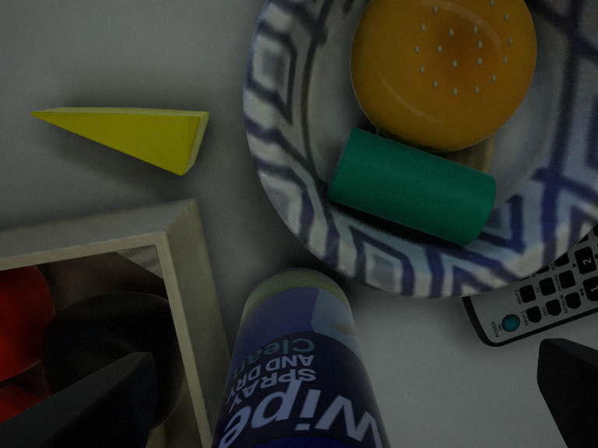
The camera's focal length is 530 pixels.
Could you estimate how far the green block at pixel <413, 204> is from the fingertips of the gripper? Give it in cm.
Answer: 10.7 cm
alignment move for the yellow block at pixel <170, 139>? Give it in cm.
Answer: left: 5.7 cm, up: 3.6 cm
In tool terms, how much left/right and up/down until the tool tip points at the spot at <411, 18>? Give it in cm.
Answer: right: 3.3 cm, up: 8.0 cm
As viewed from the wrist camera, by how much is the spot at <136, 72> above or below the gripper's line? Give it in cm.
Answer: up: 6.1 cm
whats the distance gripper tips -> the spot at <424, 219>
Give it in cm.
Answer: 11.0 cm
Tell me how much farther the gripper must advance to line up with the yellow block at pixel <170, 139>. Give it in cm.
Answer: 10.9 cm
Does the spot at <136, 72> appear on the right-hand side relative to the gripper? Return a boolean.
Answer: false
